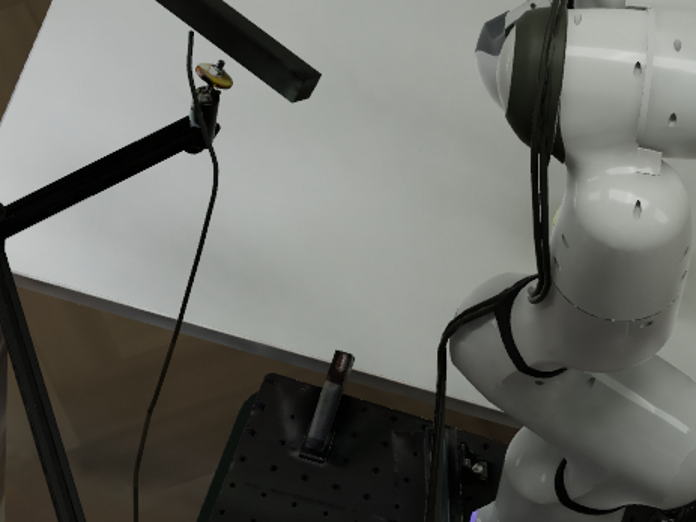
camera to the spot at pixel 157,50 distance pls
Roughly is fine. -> 3.6 metres
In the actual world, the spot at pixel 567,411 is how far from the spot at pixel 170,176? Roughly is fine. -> 0.8 metres
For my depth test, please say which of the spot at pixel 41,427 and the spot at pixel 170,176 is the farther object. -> The spot at pixel 170,176
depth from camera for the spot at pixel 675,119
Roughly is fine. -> 2.6 metres
